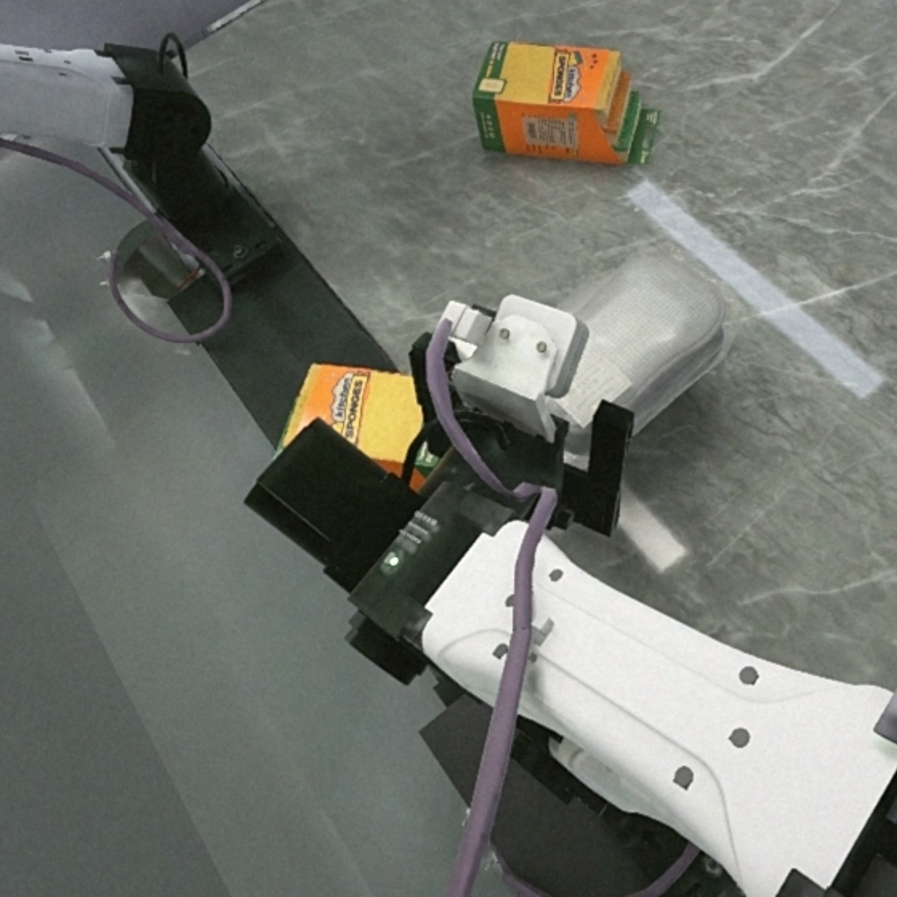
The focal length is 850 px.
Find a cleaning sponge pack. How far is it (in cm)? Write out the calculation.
Pixel: (532, 114)
Endpoints: (472, 93), (661, 111)
Apparent size = sqrt((661 - 472)^2 + (111 - 93)^2) = 190 px
Real size: about 18.2 cm
Depth = focal length * real size / apparent size = 850 * 18.2 / 190 = 81.4 cm
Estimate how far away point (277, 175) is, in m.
0.833
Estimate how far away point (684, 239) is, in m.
0.736
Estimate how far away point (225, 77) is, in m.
0.904
